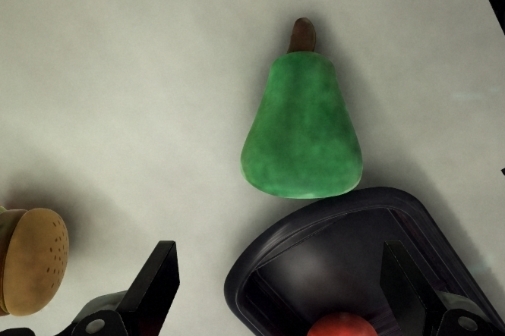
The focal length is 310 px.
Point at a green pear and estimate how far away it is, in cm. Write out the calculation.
Position in the image: (306, 120)
Edges: (262, 97), (354, 129)
Size in pixels = √((354 - 262)² + (129 - 97)²) = 97 px
Real size ≈ 5.2 cm
Distance = focal length × real size / size in pixels = 310 × 5.2 / 97 = 16.6 cm
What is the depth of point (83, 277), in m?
0.258
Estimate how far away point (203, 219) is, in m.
0.234
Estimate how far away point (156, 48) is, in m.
0.193
